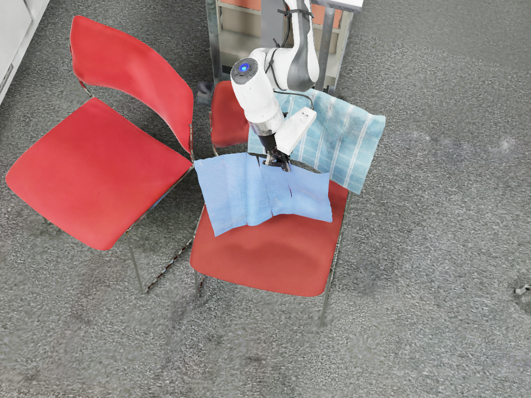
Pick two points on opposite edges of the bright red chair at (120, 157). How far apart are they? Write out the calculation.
Actual size ≈ 60.5 cm
Edges: (84, 243), (163, 58)
Size in the image = sqrt((163 - 84)^2 + (243 - 58)^2) = 201 px
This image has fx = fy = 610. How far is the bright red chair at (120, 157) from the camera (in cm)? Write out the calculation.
Depth = focal length * actual size / size in the image = 610 * 60.5 / 201 = 183.6 cm
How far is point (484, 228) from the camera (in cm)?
252.8
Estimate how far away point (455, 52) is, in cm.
286.5
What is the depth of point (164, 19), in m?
2.781
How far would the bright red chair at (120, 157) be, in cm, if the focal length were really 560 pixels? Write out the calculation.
Depth = focal length * actual size / size in the image = 560 * 60.5 / 201 = 168.6 cm
